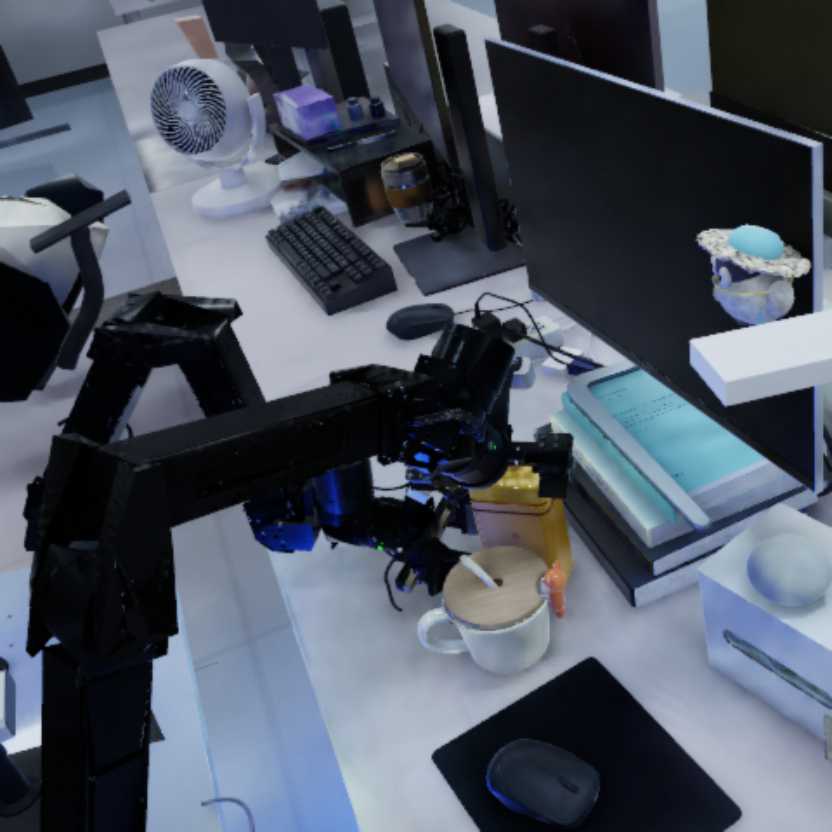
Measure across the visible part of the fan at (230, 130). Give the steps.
Real size ≈ 18.7 cm
Endpoints: (180, 154), (264, 115)
Size in pixels = √((264 - 180)² + (154 - 115)²) = 93 px
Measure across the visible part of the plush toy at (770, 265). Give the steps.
Real size ≈ 6.6 cm
Endpoints: (714, 283), (802, 256)
Size in pixels = √((802 - 714)² + (283 - 256)²) = 92 px
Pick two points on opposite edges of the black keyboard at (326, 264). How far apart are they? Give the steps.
Real size ≈ 13.3 cm
Endpoints: (303, 285), (358, 238)
Size in pixels = √((358 - 303)² + (285 - 238)²) = 72 px
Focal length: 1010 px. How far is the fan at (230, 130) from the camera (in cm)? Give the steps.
Distance = focal length × real size / size in pixels = 1010 × 18.7 / 93 = 203.1 cm
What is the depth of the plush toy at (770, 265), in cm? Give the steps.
Distance = focal length × real size / size in pixels = 1010 × 6.6 / 92 = 72.5 cm
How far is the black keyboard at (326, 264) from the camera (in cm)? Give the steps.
Distance = focal length × real size / size in pixels = 1010 × 13.3 / 72 = 186.6 cm
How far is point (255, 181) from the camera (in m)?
2.15
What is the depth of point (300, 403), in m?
0.69
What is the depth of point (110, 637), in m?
0.56
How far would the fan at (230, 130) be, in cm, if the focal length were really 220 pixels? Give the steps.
Distance = focal length × real size / size in pixels = 220 × 18.7 / 93 = 44.2 cm
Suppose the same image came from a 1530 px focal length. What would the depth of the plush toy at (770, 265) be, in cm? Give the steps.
Distance = focal length × real size / size in pixels = 1530 × 6.6 / 92 = 109.8 cm
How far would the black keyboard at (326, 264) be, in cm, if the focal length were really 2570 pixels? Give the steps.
Distance = focal length × real size / size in pixels = 2570 × 13.3 / 72 = 474.7 cm
